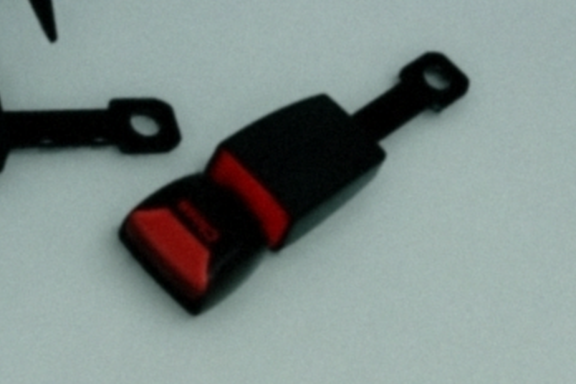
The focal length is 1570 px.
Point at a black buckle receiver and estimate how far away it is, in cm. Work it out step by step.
Position in the image: (300, 186)
Edge pixels: (313, 96), (376, 175)
Size in pixels = √((376 - 313)² + (175 - 96)²) = 101 px
Real size ≈ 4.6 cm
Depth = focal length · real size / size in pixels = 1570 · 4.6 / 101 = 71.5 cm
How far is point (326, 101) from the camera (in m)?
0.715
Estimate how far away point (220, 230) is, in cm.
65.1
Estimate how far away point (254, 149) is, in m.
0.677
